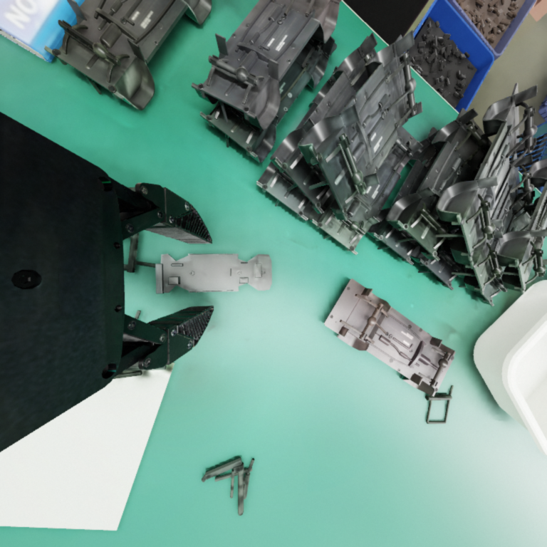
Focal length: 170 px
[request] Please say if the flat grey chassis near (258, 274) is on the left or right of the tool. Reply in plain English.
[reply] My answer: right.
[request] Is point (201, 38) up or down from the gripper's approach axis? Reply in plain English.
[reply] Move up.
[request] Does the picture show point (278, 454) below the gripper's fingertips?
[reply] Yes.
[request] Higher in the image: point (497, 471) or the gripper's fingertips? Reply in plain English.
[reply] The gripper's fingertips are higher in the image.
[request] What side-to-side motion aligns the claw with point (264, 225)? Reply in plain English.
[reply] That's 63 mm right.
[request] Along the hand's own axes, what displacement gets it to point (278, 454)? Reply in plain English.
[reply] Move the gripper 81 mm right, 236 mm down and 41 mm forward.
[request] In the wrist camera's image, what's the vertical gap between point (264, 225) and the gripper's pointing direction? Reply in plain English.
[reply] Point (264, 225) is 63 mm up.
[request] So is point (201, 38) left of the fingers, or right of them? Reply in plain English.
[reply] Confirmed: left.
